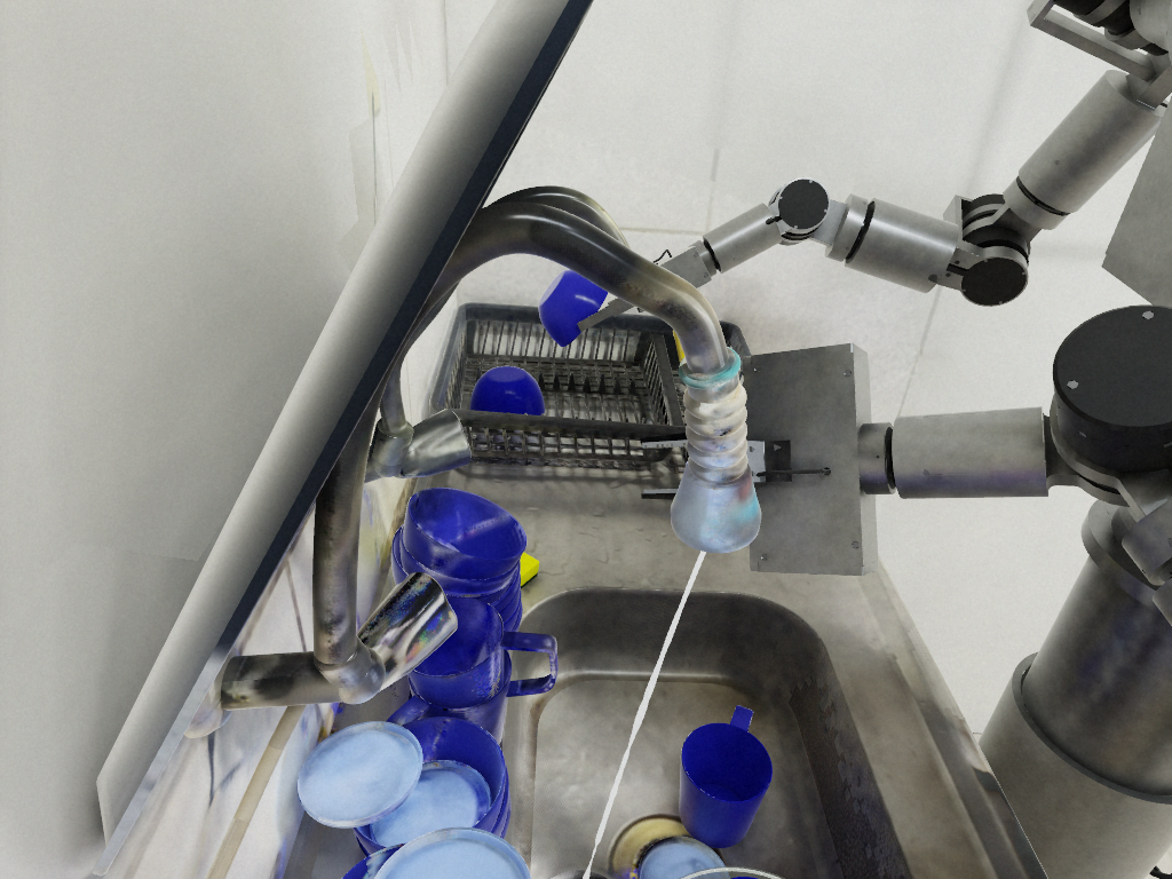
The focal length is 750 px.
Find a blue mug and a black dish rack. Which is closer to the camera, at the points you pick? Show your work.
Blue mug: at (725, 752), depth ≈ 71.8 cm
Black dish rack: at (456, 348), depth ≈ 105.8 cm
Compare the depths: 71.8 < 105.8
Answer: blue mug
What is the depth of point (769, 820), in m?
0.712
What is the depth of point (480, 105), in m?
0.155
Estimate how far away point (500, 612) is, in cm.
64.8
